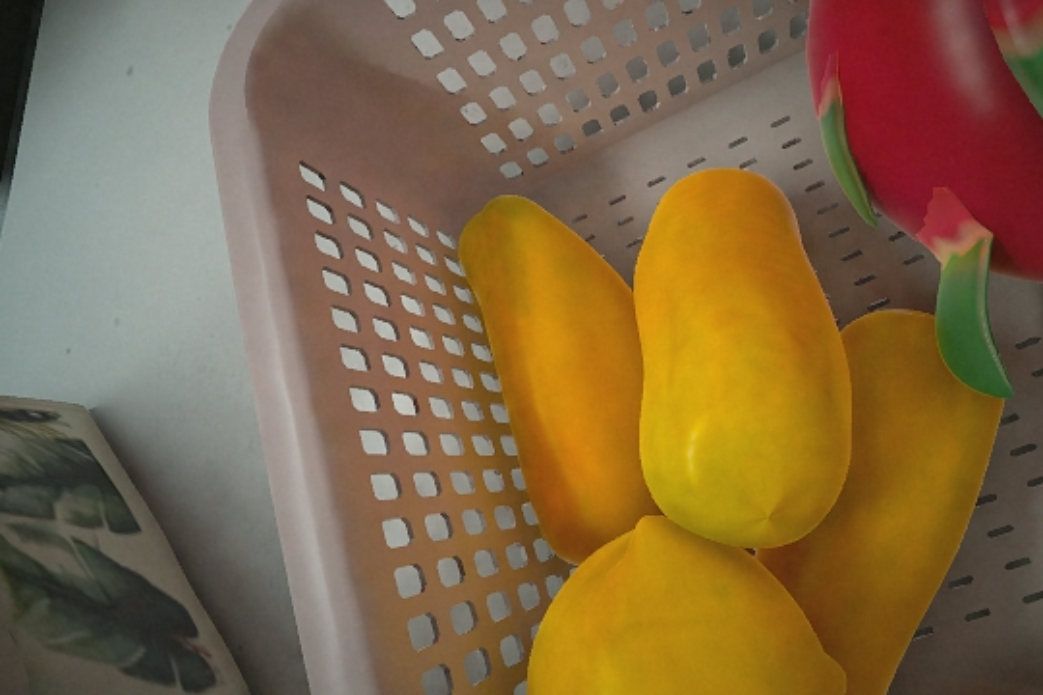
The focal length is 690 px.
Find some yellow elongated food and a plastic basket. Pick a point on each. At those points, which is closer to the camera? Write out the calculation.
Yellow elongated food: pixel (711, 452), depth ≈ 13.1 cm
Plastic basket: pixel (310, 114), depth ≈ 18.7 cm
Depths: 13.1 < 18.7
Answer: yellow elongated food
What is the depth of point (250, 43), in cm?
17.3
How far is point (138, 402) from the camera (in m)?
0.30
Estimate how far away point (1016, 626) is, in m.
0.18
